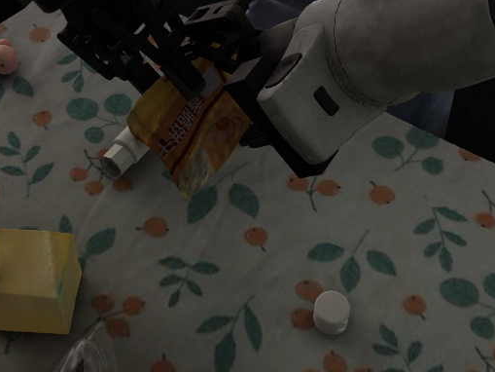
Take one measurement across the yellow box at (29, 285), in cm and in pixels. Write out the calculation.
Real size ≈ 9.3 cm
Edges: (26, 331), (33, 229)
Apparent size = √((33 − 26)² + (331 − 229)²) = 102 px
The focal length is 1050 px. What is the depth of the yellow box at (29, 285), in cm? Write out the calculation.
Depth = focal length × real size ÷ apparent size = 1050 × 9.3 ÷ 102 = 95.7 cm
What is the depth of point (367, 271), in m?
0.984
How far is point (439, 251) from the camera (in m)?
0.996
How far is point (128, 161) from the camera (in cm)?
105.0
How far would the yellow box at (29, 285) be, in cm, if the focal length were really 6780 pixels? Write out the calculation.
Depth = focal length × real size ÷ apparent size = 6780 × 9.3 ÷ 102 = 618.2 cm
